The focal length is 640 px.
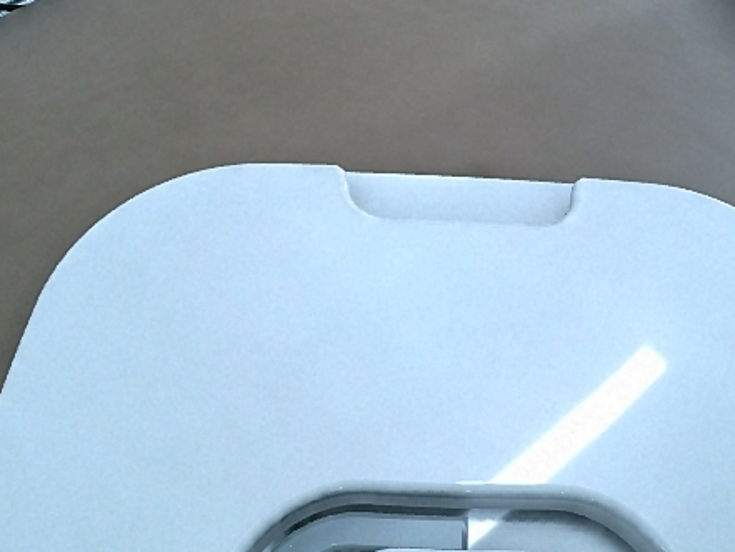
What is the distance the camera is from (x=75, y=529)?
120mm

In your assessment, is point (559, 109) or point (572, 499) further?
point (559, 109)

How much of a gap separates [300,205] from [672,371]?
10.6 centimetres

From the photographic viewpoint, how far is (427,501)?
129 millimetres

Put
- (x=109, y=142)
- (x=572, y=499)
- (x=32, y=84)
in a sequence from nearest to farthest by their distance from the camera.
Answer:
(x=572, y=499) → (x=109, y=142) → (x=32, y=84)

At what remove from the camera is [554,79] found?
242mm

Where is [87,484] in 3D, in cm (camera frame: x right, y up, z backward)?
(-6.2, -4.5, -12.7)

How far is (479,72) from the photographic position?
0.24 metres

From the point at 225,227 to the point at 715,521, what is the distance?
0.463 ft

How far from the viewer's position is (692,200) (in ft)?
0.57

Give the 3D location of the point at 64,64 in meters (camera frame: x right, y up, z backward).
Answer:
(-0.141, 0.098, -0.266)

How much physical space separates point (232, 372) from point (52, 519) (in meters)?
0.05

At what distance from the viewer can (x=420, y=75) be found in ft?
0.80

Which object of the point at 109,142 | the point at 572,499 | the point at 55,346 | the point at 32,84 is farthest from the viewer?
the point at 32,84

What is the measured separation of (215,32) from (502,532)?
24.0 cm

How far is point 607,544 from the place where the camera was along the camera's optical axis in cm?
12.4

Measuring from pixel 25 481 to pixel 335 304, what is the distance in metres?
0.09

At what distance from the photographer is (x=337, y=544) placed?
12.0 centimetres

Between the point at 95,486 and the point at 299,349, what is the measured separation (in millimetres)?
56

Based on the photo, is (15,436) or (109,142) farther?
(109,142)

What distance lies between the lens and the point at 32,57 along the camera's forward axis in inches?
10.76

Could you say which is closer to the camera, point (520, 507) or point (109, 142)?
point (520, 507)

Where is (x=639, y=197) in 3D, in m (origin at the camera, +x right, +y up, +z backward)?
(0.079, 0.023, -0.175)
